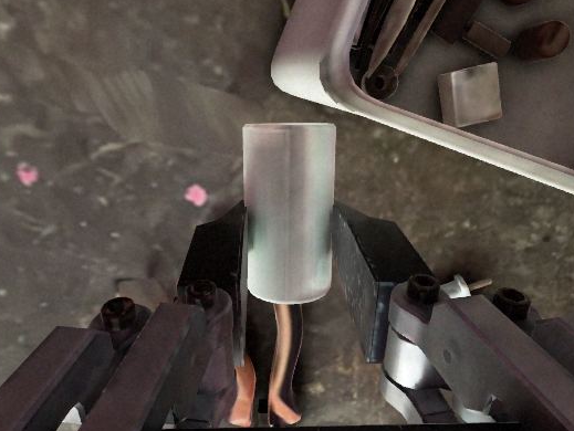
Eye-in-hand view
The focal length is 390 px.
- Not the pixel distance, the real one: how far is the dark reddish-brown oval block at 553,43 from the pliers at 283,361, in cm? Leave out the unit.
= 24.0
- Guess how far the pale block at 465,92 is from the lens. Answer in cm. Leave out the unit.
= 21.7
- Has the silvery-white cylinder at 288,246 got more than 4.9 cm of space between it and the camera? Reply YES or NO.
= YES
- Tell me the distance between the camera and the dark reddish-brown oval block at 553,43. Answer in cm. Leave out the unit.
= 21.0
